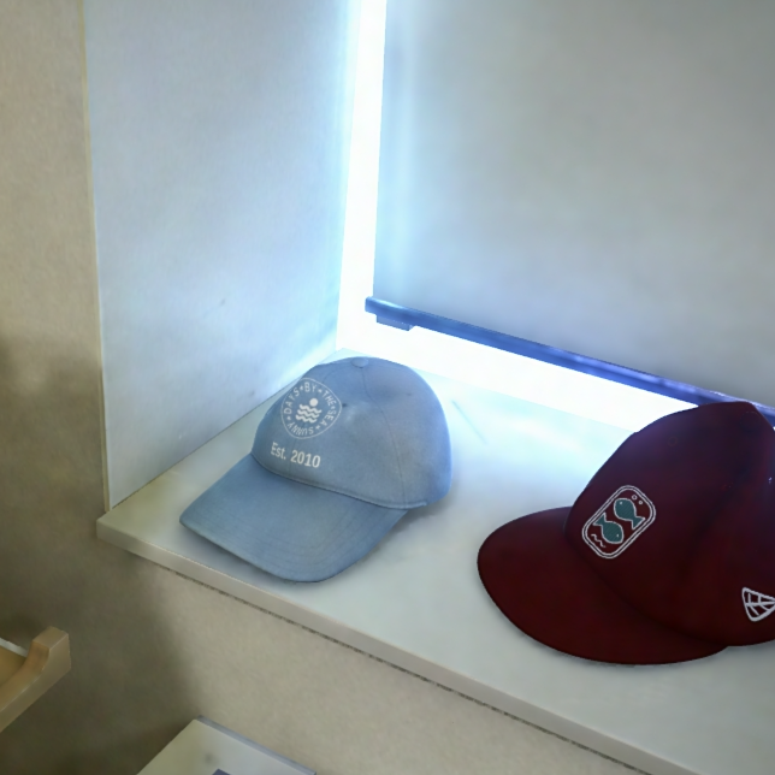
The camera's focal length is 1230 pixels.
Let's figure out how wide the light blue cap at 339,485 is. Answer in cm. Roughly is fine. Probably around 14cm.
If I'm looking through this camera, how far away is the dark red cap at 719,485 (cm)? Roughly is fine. The camera is 89cm from the dark red cap at 719,485.
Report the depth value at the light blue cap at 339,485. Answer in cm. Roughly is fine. Around 96cm.
